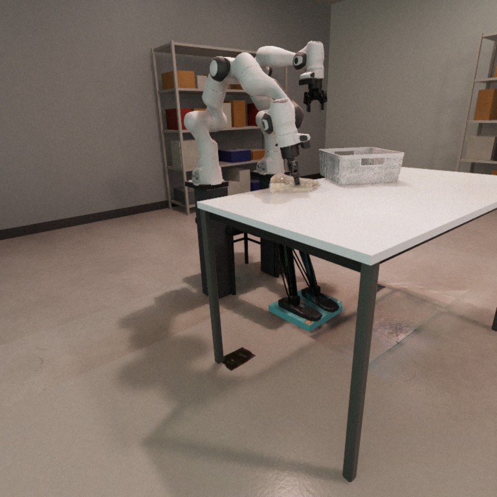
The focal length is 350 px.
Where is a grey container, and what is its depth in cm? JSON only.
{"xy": [330, 165], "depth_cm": 164.7}
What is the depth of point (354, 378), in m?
0.94
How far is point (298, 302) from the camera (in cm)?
191.1
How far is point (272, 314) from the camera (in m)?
1.99
